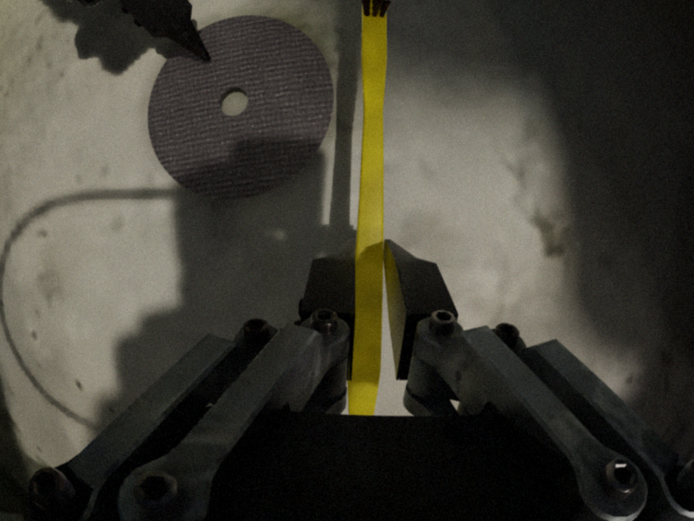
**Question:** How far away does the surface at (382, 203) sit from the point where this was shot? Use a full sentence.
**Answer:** The surface at (382, 203) lies at roughly 13.0 cm from the camera.

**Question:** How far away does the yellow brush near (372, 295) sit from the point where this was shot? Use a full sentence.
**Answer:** The yellow brush near (372, 295) lies at roughly 13.2 cm from the camera.

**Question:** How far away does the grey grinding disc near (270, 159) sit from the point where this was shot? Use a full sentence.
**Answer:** The grey grinding disc near (270, 159) lies at roughly 17.6 cm from the camera.

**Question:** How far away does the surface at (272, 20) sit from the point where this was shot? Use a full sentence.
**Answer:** The surface at (272, 20) lies at roughly 16.3 cm from the camera.

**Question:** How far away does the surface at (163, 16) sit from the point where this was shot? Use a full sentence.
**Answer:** The surface at (163, 16) lies at roughly 12.6 cm from the camera.

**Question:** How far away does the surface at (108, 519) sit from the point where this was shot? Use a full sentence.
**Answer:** The surface at (108, 519) lies at roughly 2.8 cm from the camera.

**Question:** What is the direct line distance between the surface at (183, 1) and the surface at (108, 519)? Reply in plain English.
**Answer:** Straight-line distance, the surface at (183, 1) to the surface at (108, 519): 18.5 cm.

